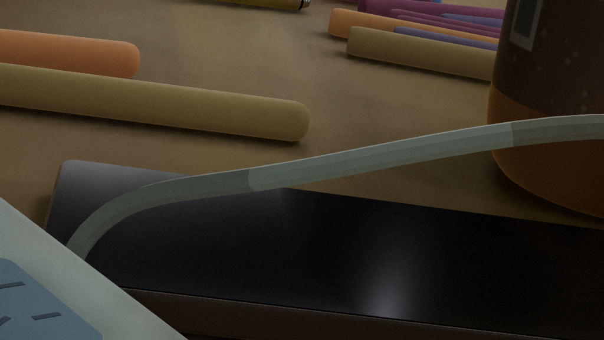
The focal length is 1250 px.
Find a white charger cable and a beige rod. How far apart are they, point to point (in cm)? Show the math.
White charger cable: pixel (451, 146), depth ≈ 22.6 cm
Beige rod: pixel (196, 107), depth ≈ 39.1 cm
Gap in the image plane ≈ 6.2 cm
Depth gap = 39.1 - 22.6 = 16.5 cm
Distance = √(gap in the image plane² + depth gap²) = √(6.2² + 16.5²) = 17.6 cm
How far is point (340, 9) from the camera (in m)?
0.57
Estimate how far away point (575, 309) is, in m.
0.29
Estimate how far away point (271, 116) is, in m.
0.40
